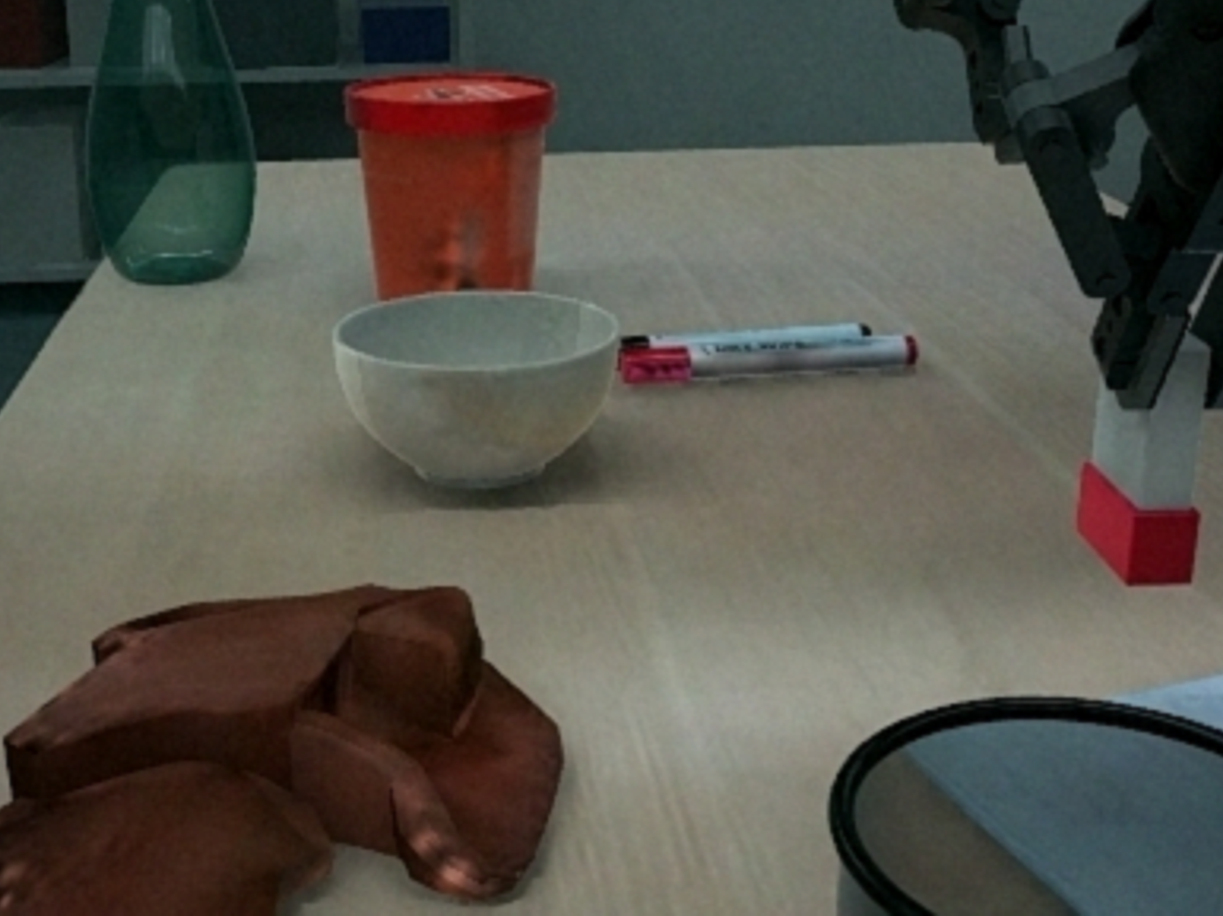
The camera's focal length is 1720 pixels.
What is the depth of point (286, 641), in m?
0.470
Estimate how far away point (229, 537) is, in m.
0.651
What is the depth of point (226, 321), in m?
0.944
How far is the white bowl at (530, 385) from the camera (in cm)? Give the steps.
Physical size ≈ 10.3 cm
Edges: (346, 389), (607, 389)
Apparent size = 607 - 346 = 261 px
Depth = focal length × physical size / apparent size = 1720 × 10.3 / 261 = 67.9 cm
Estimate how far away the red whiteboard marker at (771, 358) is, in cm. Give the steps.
Physical size ≈ 11.4 cm
Edges: (691, 363), (918, 350)
Apparent size = √((918 - 691)² + (363 - 350)²) = 227 px
Depth = focal length × physical size / apparent size = 1720 × 11.4 / 227 = 86.4 cm
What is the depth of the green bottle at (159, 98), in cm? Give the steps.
Physical size ≈ 8.8 cm
Edges: (88, 98), (243, 98)
Apparent size = 243 - 88 = 155 px
Depth = focal length × physical size / apparent size = 1720 × 8.8 / 155 = 97.7 cm
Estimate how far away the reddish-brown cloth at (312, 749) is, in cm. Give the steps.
Physical size ≈ 15.2 cm
Edges: (6, 773), (560, 731)
Apparent size = √((560 - 6)² + (773 - 731)²) = 556 px
Depth = focal length × physical size / apparent size = 1720 × 15.2 / 556 = 47.0 cm
